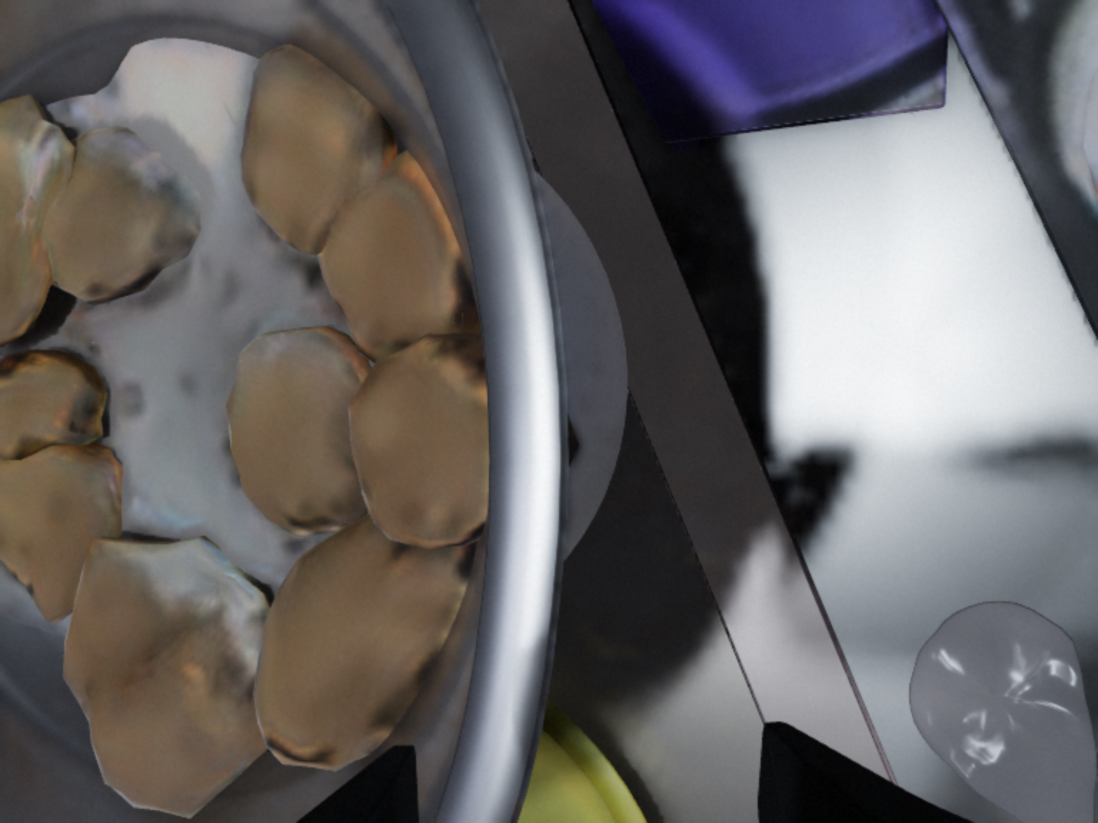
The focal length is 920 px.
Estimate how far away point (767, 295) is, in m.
0.37
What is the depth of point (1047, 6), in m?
0.30
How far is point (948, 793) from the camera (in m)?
0.36
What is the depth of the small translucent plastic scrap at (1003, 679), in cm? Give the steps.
Actual span ≈ 8.0 cm
Opposite edges: (1003, 601), (1003, 810)
Span in pixels = 810 − 601 = 209 px
Distance from the camera = focal length × actual span / span in pixels = 920 × 8.0 / 209 = 35.2 cm
